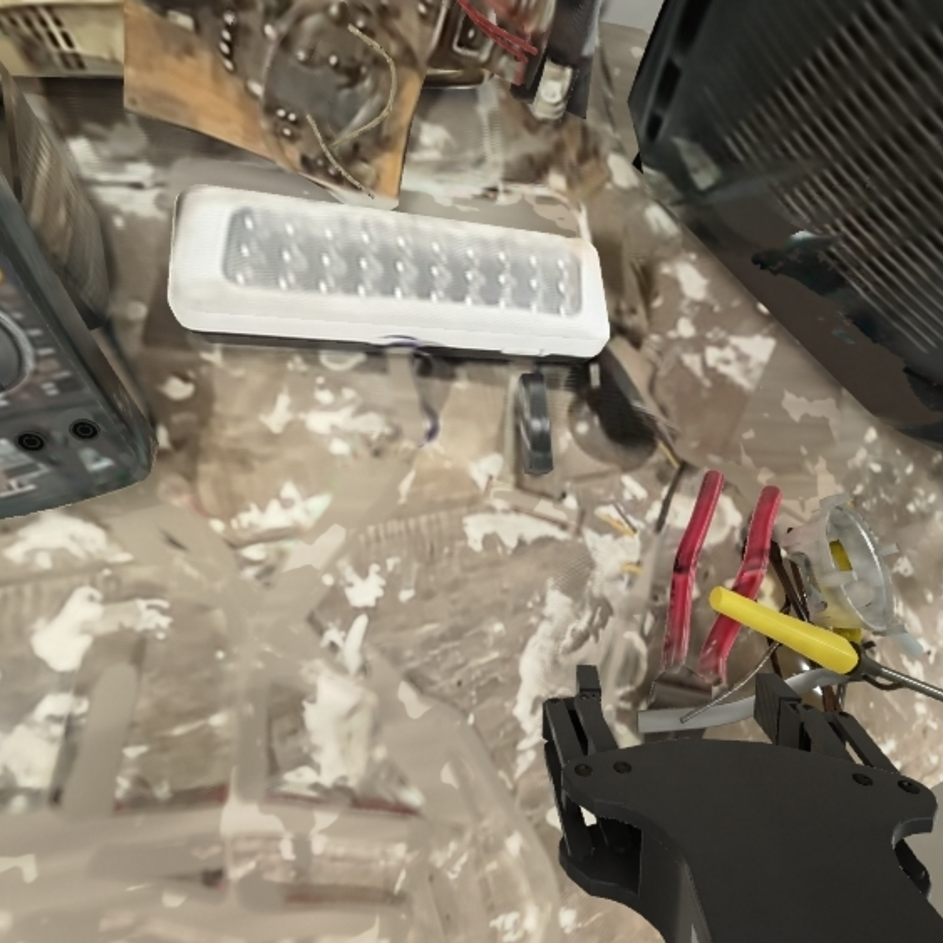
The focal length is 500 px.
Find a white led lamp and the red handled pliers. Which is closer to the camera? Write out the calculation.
White led lamp: at (275, 263), depth ~ 27.1 cm
Red handled pliers: at (687, 682), depth ~ 29.9 cm
Depths: 27.1 < 29.9
Closer: white led lamp
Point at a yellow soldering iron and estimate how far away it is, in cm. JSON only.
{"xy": [826, 649], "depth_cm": 29.5}
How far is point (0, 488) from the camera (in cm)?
21.6
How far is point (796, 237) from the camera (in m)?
0.362
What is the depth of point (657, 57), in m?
0.338
